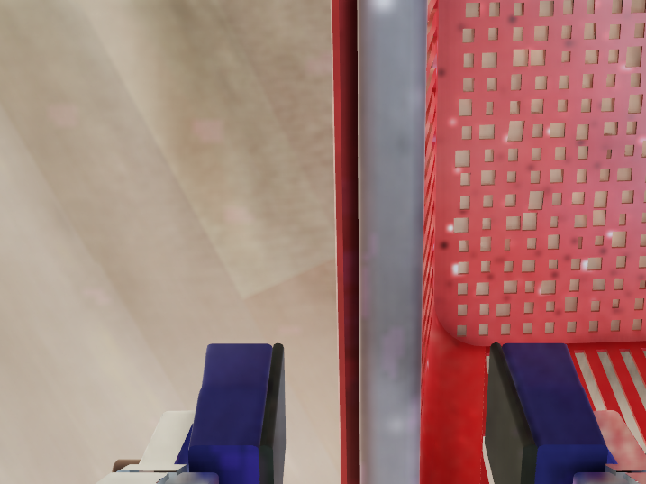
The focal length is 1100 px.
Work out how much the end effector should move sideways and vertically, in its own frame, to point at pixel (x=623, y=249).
Move 0.079 meters to the right and 0.031 meters down.

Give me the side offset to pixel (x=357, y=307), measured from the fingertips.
I'd say 0.005 meters to the left.

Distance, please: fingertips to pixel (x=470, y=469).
About 0.126 meters straight-line.

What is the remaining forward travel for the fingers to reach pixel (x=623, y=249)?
Looks like 0.156 meters.

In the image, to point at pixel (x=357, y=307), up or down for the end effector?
Up, in its own frame.

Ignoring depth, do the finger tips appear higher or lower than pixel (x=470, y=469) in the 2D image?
The finger tips are higher in the 2D image.

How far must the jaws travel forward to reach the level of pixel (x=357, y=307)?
Pixel (x=357, y=307) is 0.012 meters ahead.

